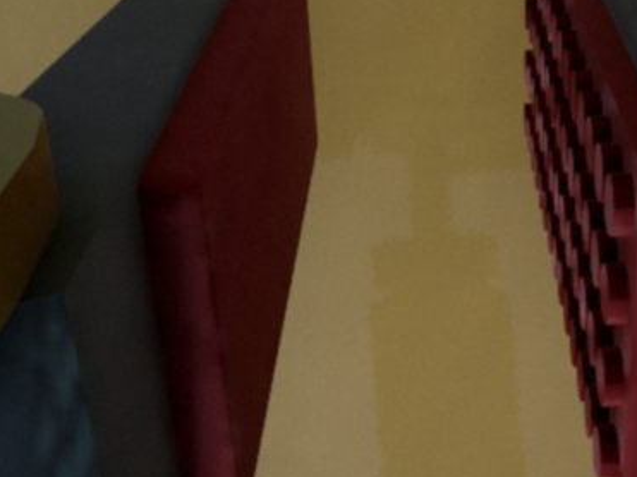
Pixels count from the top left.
Which would the camera see as farther away: the spot at pixel (565, 66) or the spot at pixel (297, 422)?
the spot at pixel (297, 422)

distance camera the spot at pixel (534, 223)
Round it.
7 inches

What's the distance from my viewpoint to the spot at pixel (457, 237)? Round it.
7 inches

Please report the distance between the lens and the spot at pixel (495, 122). Round it.
7 inches

Range to the spot at pixel (526, 59)? Round it.
4 inches

Depth to the spot at pixel (522, 14), please. Round it.
6 inches

